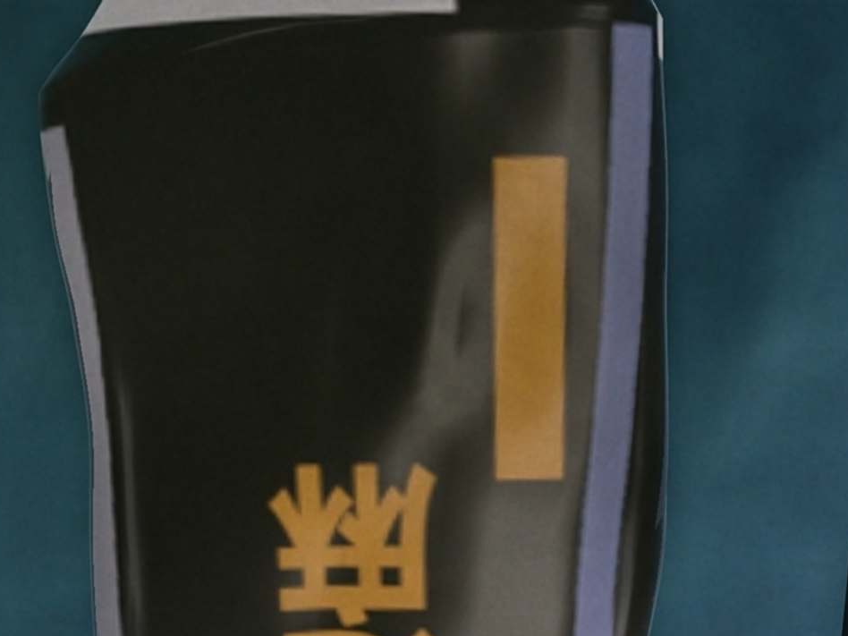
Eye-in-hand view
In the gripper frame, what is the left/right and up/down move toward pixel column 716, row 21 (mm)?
right 37 / up 59

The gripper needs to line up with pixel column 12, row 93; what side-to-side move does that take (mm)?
left 49

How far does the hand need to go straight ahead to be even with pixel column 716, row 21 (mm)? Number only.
33

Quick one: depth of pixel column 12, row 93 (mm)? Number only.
99

